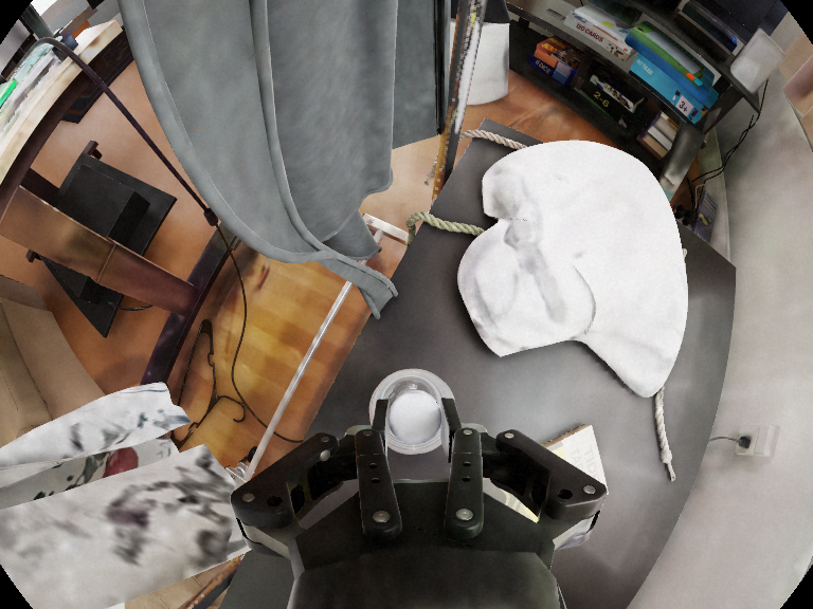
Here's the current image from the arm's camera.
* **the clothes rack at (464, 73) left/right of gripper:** Right
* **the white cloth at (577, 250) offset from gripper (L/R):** Right: 19.3 centimeters
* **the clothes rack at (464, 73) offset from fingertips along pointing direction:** 13.6 centimeters
